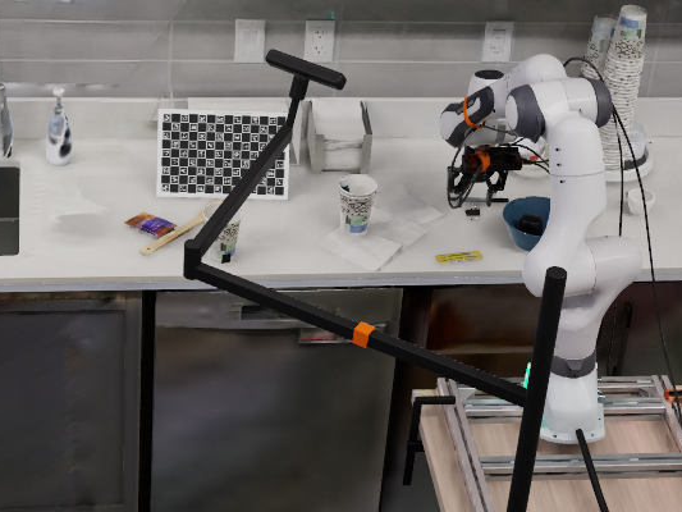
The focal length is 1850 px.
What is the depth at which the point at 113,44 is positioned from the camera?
14.437 ft

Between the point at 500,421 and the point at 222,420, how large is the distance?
74.5 centimetres

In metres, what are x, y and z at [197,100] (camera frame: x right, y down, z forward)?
(-0.344, -0.374, 4.440)

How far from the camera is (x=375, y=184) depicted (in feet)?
13.766

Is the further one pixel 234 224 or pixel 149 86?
pixel 149 86

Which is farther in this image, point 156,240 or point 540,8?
point 540,8

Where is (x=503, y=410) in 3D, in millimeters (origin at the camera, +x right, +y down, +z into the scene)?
(340, 323, 3860)

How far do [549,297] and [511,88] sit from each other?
1021 millimetres

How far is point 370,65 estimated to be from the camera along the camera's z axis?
452.9 cm

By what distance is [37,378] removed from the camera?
4197mm

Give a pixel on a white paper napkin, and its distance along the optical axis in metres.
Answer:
(339, 243), 4.206 metres

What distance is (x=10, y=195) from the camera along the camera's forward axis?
445.9cm

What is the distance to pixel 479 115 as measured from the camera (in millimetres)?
3944

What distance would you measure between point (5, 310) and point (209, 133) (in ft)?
2.082

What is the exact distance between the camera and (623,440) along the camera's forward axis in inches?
152.29

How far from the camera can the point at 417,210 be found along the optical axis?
434.9 cm

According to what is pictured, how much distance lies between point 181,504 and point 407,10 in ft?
4.287

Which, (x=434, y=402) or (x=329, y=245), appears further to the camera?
(x=329, y=245)

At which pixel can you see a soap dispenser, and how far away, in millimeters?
(63, 145), 4362 millimeters

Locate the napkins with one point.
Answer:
(328,114)
